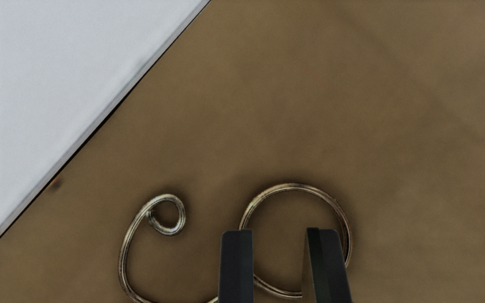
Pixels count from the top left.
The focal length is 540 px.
Say whether the metal hook at [172, 198] is left of the gripper. Return a boolean. true
What is the current distance between the fingertips and pixel [458, 53]? About 3.2 in from pixel [458, 53].
you're the gripper. is pixel [364, 84] less than 1 in from your fingertips? Return a boolean. false
how far in front of the tool tip is the metal hook at [172, 198], along the approach Estimated 1.1 in.
In this wrist-cam shot, is pixel [427, 96] right of the fingers? Return a boolean. true
